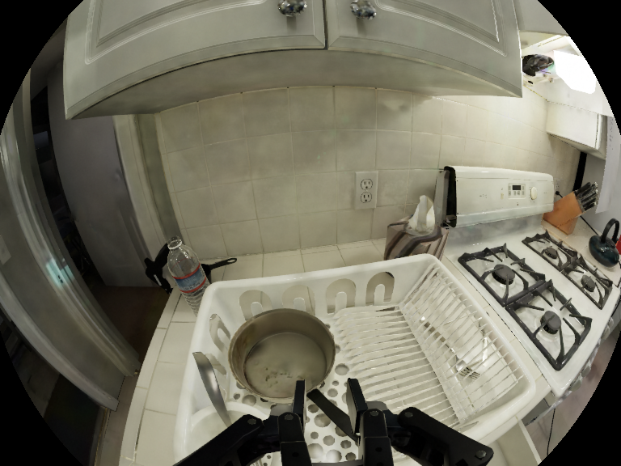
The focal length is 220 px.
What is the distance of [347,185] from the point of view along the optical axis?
1.935ft

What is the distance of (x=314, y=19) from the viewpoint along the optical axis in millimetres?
166

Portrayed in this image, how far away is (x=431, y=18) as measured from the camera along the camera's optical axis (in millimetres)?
166

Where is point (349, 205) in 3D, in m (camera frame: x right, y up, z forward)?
(0.110, 0.076, 0.620)

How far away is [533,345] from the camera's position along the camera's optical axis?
27.2cm

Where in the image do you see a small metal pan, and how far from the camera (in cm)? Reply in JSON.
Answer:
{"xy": [265, 353], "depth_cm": 34.7}

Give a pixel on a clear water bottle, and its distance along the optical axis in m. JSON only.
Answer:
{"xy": [192, 290], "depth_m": 0.377}

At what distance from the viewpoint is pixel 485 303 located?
0.403 metres

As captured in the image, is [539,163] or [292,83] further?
[539,163]

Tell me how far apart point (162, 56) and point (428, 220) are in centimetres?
53.7

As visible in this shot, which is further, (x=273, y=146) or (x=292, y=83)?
(x=273, y=146)

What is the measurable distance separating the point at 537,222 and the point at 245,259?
1.282 m

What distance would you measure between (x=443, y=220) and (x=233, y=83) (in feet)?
2.109

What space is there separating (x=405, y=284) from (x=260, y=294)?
1.059 ft

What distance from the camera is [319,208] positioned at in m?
0.611

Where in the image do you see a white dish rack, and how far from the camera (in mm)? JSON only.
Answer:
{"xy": [355, 336], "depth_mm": 360}

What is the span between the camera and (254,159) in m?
0.523

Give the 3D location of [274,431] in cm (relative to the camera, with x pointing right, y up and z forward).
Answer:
(-1.8, -10.0, 8.1)

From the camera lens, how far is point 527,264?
1.613 ft

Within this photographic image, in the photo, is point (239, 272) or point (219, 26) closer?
point (219, 26)

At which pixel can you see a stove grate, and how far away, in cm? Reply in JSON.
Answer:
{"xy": [488, 252], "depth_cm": 56.5}
